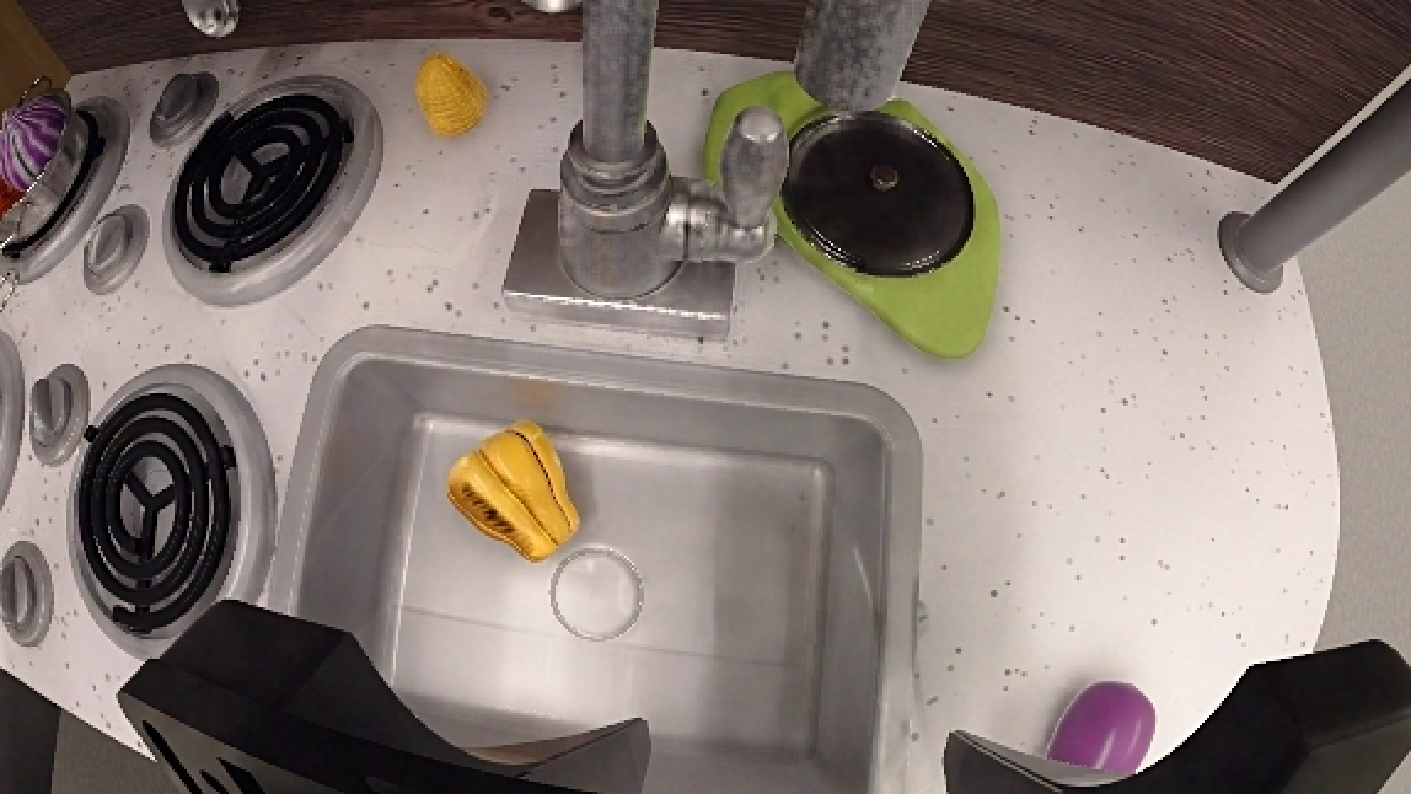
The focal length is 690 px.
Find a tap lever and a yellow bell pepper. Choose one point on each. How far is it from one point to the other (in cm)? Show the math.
Tap lever: pixel (753, 161), depth ≈ 19.8 cm
Yellow bell pepper: pixel (502, 485), depth ≈ 26.1 cm
Offset in the image plane ≈ 15.2 cm
Depth offset = 26.1 - 19.8 = 6.3 cm
Total distance = √(offset in the image plane² + depth offset²) = √(15.2² + 6.3²) = 16.5 cm
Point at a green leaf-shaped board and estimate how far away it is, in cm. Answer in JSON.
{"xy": [935, 313], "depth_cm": 28.0}
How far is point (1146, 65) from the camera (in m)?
0.297
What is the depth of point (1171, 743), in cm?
23.5
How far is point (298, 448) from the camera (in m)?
0.226
